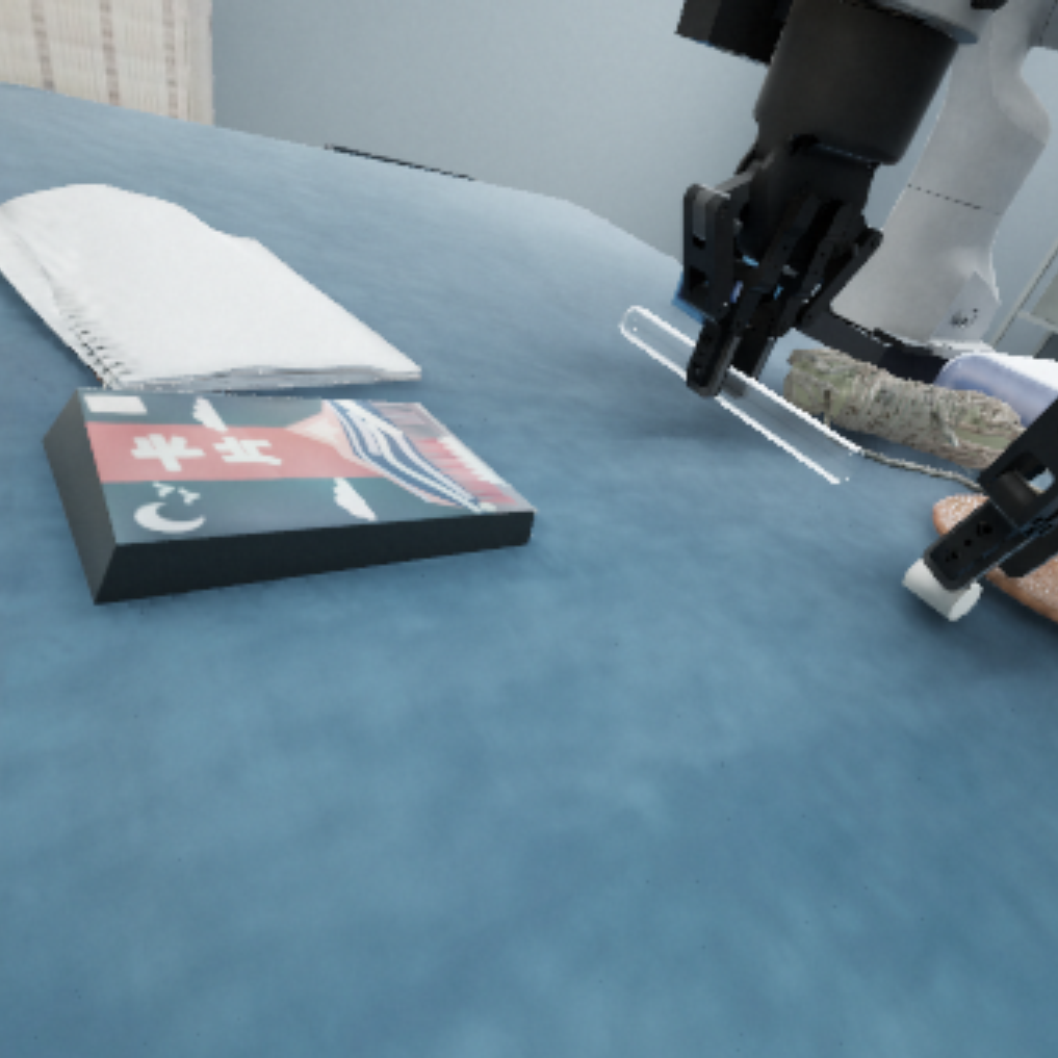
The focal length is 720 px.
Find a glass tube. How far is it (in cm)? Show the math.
Pixel: (759, 410)
Opposite edges: (724, 383), (854, 470)
Size in the image = √((854 − 724)² + (470 − 383)²) = 156 px
Actual size ≈ 8.8 cm
Distance from the camera = focal length × actual size / size in the image = 720 × 8.8 / 156 = 40.6 cm
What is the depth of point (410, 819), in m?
0.179
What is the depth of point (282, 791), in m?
0.177
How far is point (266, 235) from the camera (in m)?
0.539
